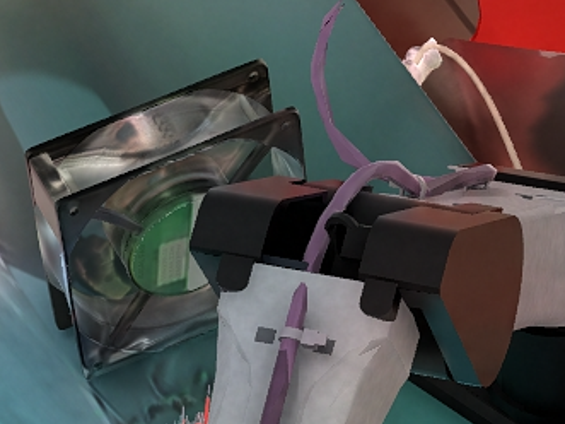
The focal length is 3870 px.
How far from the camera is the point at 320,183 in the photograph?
1419 millimetres

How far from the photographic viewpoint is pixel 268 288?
1.323 meters

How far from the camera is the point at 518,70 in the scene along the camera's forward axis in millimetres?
2201

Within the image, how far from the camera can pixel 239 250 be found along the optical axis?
132.7cm

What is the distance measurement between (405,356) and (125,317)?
46.9 centimetres

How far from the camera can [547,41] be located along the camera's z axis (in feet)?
9.129

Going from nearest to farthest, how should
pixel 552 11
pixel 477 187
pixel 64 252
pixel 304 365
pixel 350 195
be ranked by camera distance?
pixel 304 365
pixel 350 195
pixel 477 187
pixel 64 252
pixel 552 11

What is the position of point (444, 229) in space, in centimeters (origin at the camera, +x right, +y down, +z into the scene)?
(5.5, 0.6, 132.0)

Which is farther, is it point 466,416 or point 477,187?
point 466,416

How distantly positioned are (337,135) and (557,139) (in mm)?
490

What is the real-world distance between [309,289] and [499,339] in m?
0.114

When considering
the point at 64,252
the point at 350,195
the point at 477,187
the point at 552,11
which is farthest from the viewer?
the point at 552,11

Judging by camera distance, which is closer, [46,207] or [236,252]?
[236,252]

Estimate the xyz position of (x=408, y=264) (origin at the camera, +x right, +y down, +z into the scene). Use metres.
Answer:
(0.043, 0.018, 1.312)

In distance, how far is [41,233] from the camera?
1.773 metres

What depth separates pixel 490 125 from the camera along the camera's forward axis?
2.180 meters

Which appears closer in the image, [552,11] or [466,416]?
[466,416]

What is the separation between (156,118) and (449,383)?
17.9cm

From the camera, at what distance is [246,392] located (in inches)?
51.63

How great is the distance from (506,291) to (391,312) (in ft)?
0.343

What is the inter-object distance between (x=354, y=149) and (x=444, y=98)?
0.541 m

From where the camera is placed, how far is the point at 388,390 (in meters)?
1.335

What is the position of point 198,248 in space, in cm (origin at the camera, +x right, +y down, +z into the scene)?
(-2.9, 1.3, 133.1)
